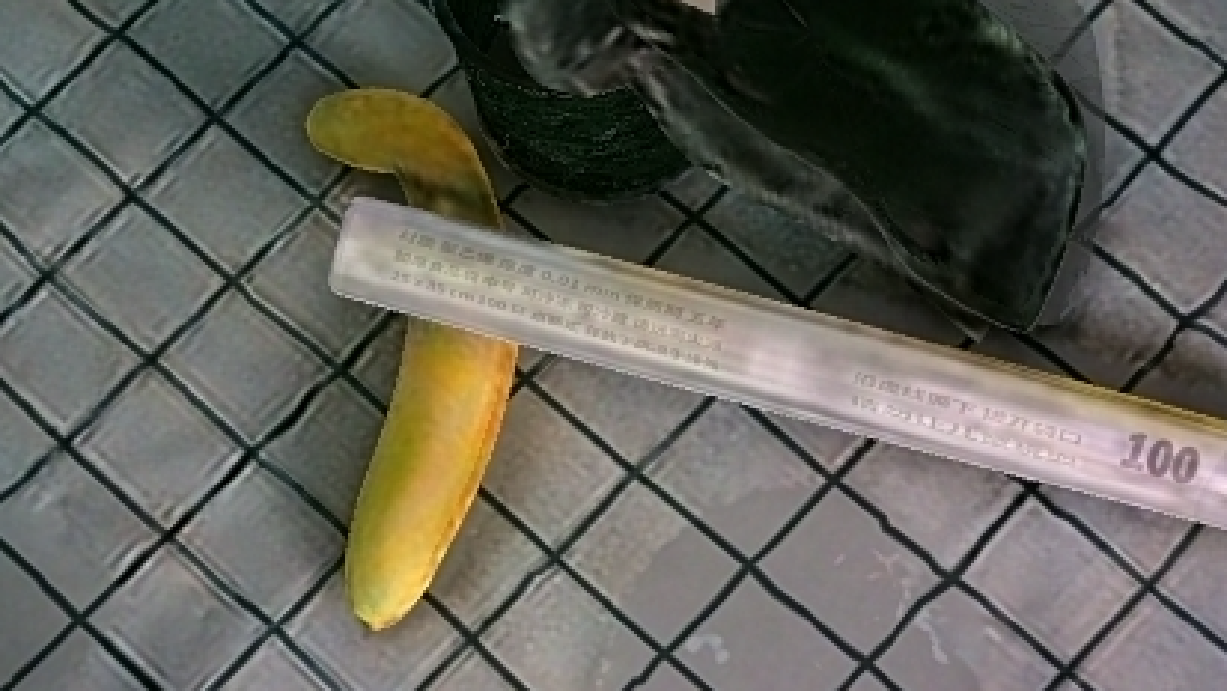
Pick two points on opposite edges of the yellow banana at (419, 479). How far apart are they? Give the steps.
Physical size ≈ 3.4 cm
Endpoints: (369, 466), (473, 494)
Size in the image = √((473 - 369)² + (494 - 466)²) = 108 px
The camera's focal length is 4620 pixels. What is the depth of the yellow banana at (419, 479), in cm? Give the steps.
Depth = focal length · physical size / size in the image = 4620 · 3.4 / 108 = 145.4 cm
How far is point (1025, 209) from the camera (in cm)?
146.6
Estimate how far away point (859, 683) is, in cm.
142.3
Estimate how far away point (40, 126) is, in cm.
152.7
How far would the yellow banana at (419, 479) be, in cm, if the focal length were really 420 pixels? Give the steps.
Depth = focal length · physical size / size in the image = 420 · 3.4 / 108 = 13.2 cm
